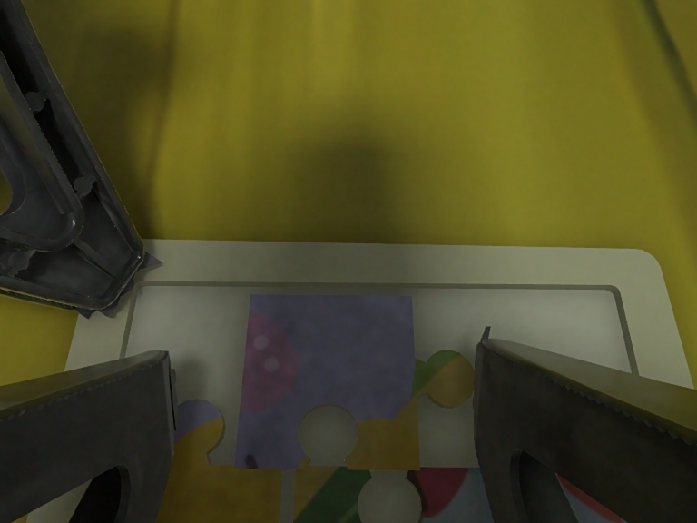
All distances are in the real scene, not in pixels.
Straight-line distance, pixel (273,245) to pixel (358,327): 2.3 cm.
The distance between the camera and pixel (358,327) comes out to 9.4 cm.
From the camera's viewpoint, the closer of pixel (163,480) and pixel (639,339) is pixel (163,480).
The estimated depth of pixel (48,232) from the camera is 8.6 cm.
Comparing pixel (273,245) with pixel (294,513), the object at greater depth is pixel (273,245).
